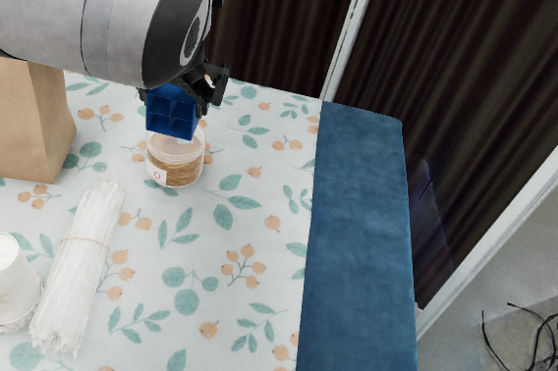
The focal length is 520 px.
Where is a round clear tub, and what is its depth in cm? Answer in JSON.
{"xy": [172, 171], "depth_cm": 71.8}
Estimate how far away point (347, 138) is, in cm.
87.7
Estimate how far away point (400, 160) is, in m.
0.86
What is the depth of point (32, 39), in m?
0.37
